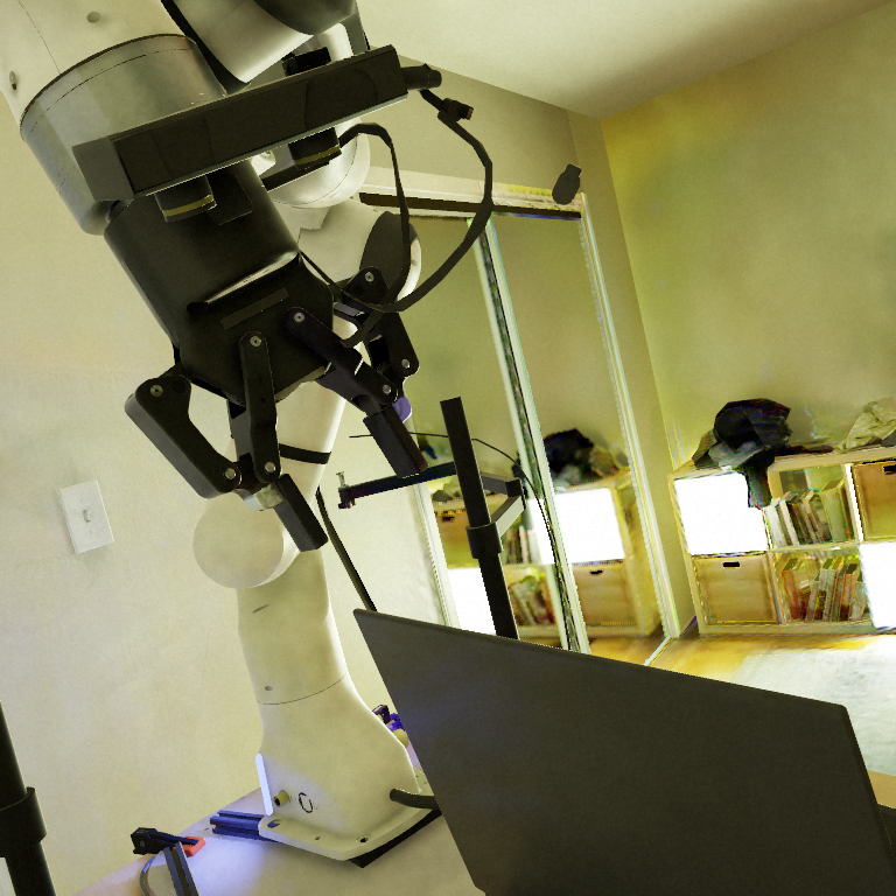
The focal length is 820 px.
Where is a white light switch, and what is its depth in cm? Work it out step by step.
Position in the image: (76, 509)
Endpoints: (76, 484), (94, 548)
Size in the image = √((94 − 76)² + (548 − 484)²) = 66 px
Real size ≈ 12.5 cm
Distance = focal length × real size ÷ size in the image = 820 × 12.5 ÷ 66 = 155.3 cm
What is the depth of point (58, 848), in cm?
141.3
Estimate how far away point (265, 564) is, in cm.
82.9
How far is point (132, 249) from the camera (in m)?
0.355
